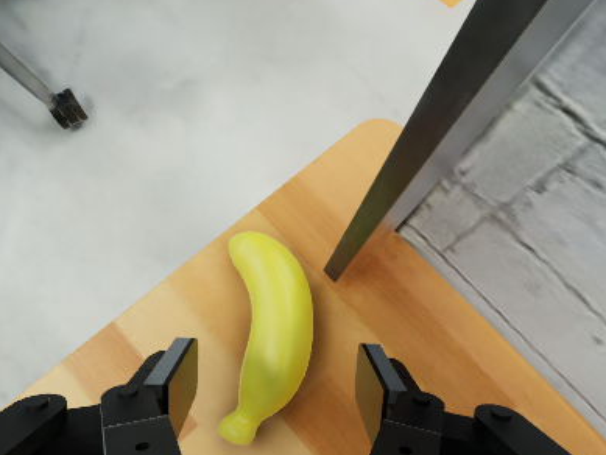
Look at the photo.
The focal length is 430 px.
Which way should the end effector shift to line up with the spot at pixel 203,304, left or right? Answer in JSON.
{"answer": "left"}
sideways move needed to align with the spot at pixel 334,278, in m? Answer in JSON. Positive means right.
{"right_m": 0.027}
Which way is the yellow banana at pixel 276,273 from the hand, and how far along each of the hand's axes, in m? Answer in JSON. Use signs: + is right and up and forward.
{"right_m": -0.001, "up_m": 0.025, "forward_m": 0.041}
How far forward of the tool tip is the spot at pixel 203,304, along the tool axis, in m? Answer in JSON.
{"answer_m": 0.065}
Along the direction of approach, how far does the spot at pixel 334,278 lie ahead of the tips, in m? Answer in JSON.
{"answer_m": 0.067}
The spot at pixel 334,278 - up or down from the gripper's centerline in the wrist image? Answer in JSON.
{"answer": "up"}
